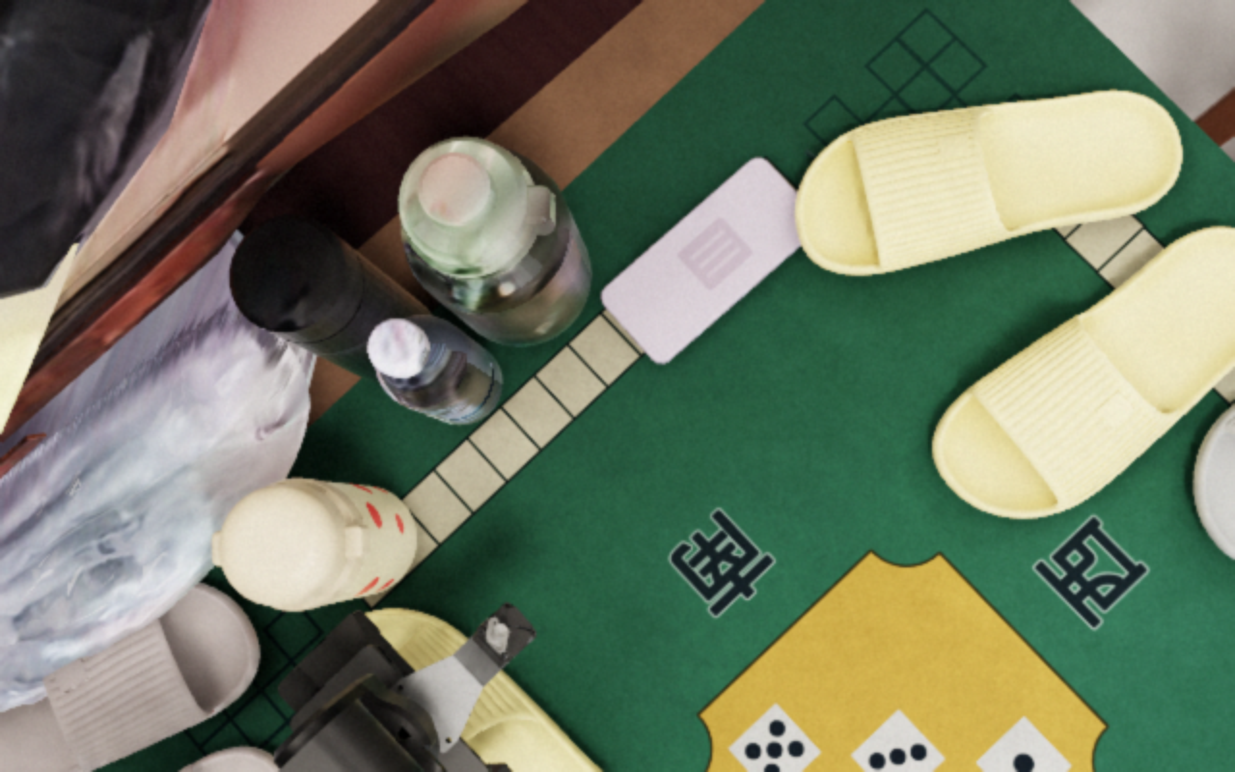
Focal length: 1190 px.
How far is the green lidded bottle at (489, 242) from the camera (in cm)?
68.4
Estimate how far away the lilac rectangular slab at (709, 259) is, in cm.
82.2
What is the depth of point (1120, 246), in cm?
81.3
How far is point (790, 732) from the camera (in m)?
0.793
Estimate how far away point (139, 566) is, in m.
0.762
